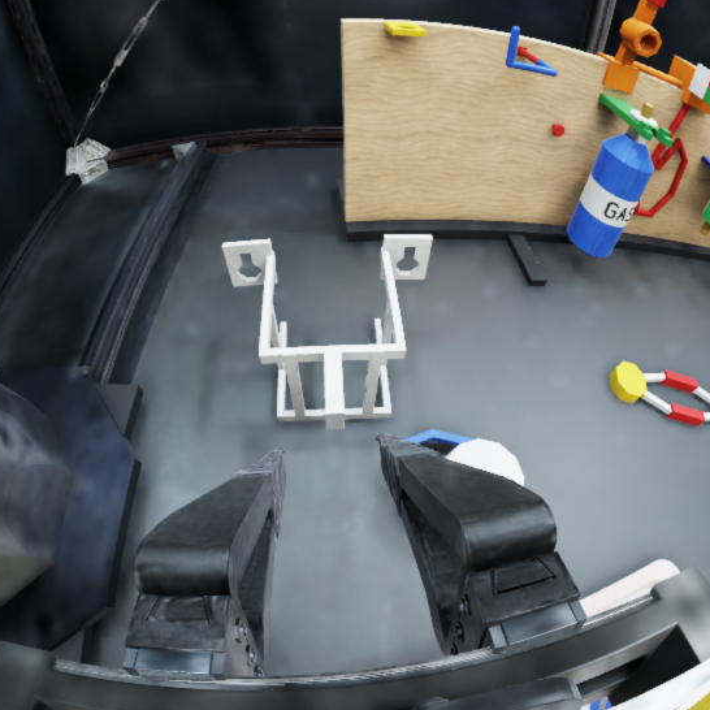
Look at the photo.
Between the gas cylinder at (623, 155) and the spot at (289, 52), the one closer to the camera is the gas cylinder at (623, 155).
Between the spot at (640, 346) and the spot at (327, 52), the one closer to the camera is the spot at (640, 346).
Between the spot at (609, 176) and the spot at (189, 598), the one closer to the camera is the spot at (189, 598).
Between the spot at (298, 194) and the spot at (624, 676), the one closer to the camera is the spot at (624, 676).
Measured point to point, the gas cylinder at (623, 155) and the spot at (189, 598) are 34.0 cm apart.
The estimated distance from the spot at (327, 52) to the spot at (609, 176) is 29.9 cm.
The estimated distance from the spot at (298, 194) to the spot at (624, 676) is 40.9 cm.
